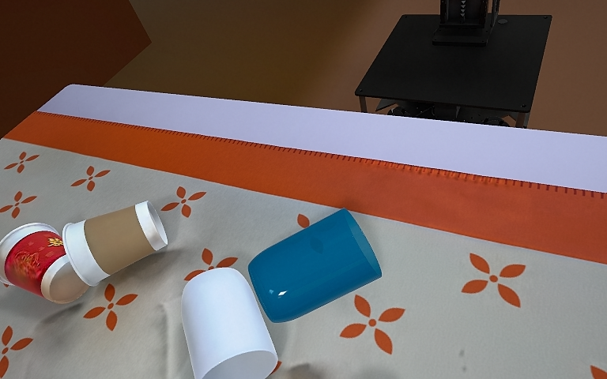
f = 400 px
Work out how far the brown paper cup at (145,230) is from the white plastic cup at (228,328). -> Roughly 0.5 feet
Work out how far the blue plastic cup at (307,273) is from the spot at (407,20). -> Roughly 4.6 feet
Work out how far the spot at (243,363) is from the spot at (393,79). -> Roughly 3.6 feet
